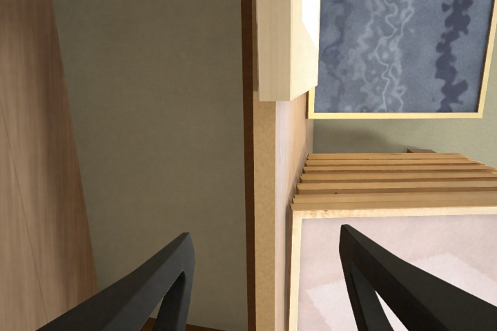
Can you confirm point <253, 205> lies to the right of the end effector? Return a boolean. false
Find the distance between point <253, 205> and the camera. about 47.8 cm
would 4 cm of forward travel leave the gripper short of point <279, 54>
Return a boolean. true
How far in front of the tool tip does point <397, 194> sit along the tool axis, ignoring sideways offset? about 20.4 cm
